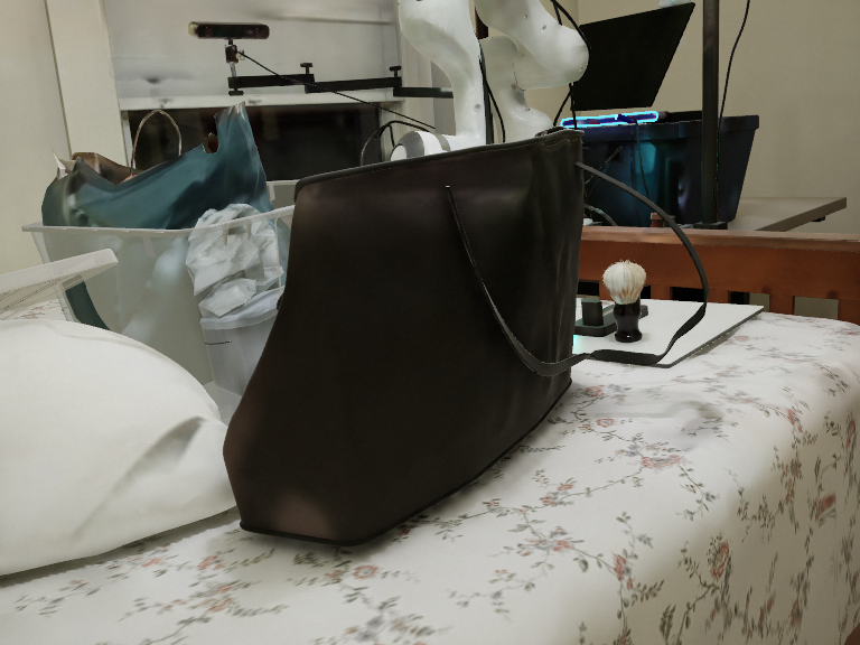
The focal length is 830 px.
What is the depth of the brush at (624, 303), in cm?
112.0
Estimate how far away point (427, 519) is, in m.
0.705
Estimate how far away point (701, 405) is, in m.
0.871
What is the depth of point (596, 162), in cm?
181.3
